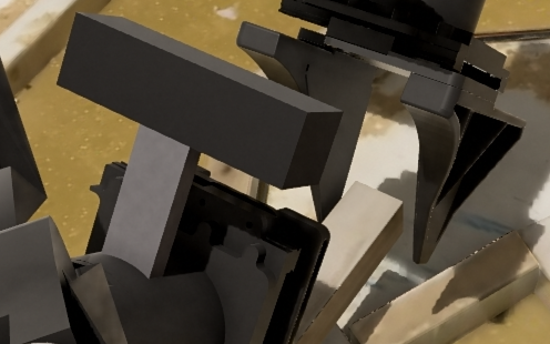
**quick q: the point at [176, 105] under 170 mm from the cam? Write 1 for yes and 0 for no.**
0

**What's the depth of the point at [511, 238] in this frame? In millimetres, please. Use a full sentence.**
The estimated depth of the point at [511, 238] from the camera is 588 mm.

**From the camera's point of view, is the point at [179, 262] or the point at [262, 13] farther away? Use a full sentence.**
Of the two, the point at [262, 13] and the point at [179, 262], the farther is the point at [262, 13].

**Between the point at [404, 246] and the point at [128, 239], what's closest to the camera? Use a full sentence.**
Of the two, the point at [404, 246] and the point at [128, 239], the one nearest the camera is the point at [128, 239].

